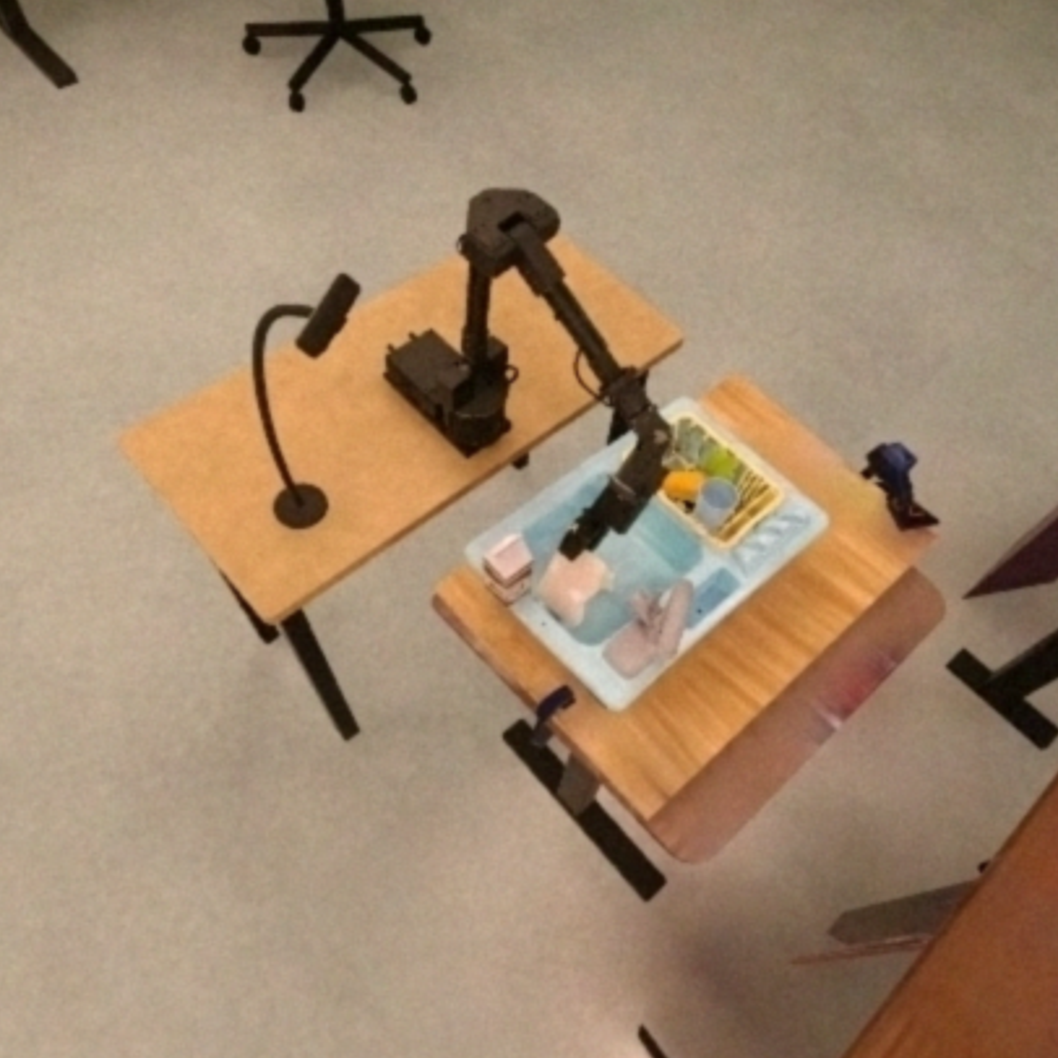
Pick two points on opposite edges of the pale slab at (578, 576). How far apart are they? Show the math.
Physical span: about 8.6 cm
Opposite edges: (550, 609), (596, 557)
Apparent span = sqrt((596 - 550)^2 + (609 - 557)^2) = 69 px
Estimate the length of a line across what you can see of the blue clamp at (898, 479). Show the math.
Physical span: about 13.8 cm
Opposite edges: (875, 448), (931, 525)
Apparent span = sqrt((931 - 875)^2 + (525 - 448)^2) = 95 px
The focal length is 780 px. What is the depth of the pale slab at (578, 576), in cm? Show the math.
Depth = focal length * physical span / apparent span = 780 * 8.6 / 69 = 97.2 cm
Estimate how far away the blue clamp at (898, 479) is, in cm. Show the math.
Depth = focal length * physical span / apparent span = 780 * 13.8 / 95 = 113.3 cm
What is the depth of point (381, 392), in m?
1.18
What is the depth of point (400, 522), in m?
1.07
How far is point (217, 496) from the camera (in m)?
1.07
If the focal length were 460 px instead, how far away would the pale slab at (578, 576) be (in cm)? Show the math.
Depth = focal length * physical span / apparent span = 460 * 8.6 / 69 = 57.3 cm
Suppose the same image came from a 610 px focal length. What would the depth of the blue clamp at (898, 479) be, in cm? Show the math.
Depth = focal length * physical span / apparent span = 610 * 13.8 / 95 = 88.6 cm
